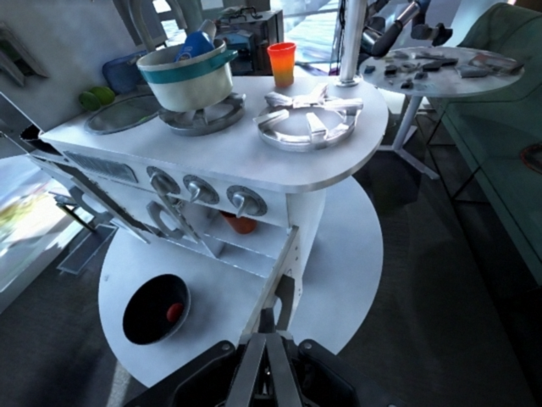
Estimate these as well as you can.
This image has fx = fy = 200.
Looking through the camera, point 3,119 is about nineteen inches away.
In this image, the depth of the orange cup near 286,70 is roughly fourteen inches.
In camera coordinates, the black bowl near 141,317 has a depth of twenty-two inches.
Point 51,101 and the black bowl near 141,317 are twenty-one inches apart.
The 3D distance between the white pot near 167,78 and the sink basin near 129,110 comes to eleven inches.
